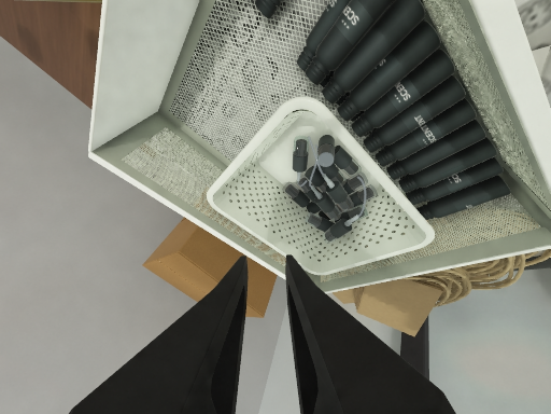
[request] How far forward is the black perfume bottle located at (x=471, y=198), measured from the fingertips along where the gripper points? A rough figure will do.
[reply] 4 inches.
[request] How far forward is the white perforated basket located at (x=301, y=118), measured from the fingertips along where the gripper points?
Options: 15 inches | 7 inches
[reply] 7 inches
[request] How far forward is the white mesh tray located at (x=132, y=100), measured from the fingertips along where the gripper points?
Options: 6 inches | 3 inches | 2 inches | 11 inches
[reply] 6 inches
[request] How far forward is the dark grey sprayer located at (x=320, y=199), measured from the fingertips along where the gripper points?
Options: 12 inches | 21 inches | 6 inches
[reply] 6 inches
[request] How far forward is the surface at (x=174, y=95), measured from the fingertips along where the gripper points?
Options: 4 inches | 6 inches | 8 inches
[reply] 8 inches
[request] How far forward is the surface at (x=235, y=43), measured from the fingertips along where the gripper points?
Options: 13 inches | 7 inches
[reply] 7 inches
